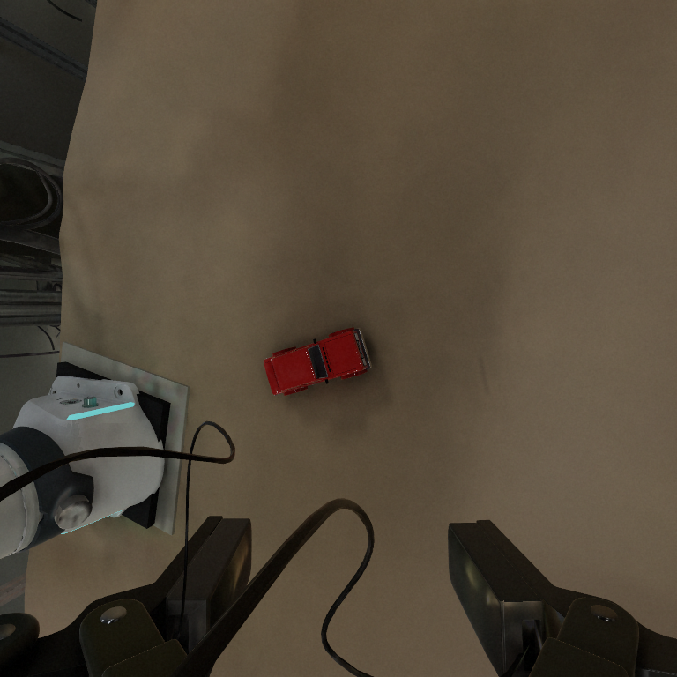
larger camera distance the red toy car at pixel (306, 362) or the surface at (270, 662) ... The surface at (270, 662).
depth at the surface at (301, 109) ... 41 cm.
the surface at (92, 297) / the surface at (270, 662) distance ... 52 cm.
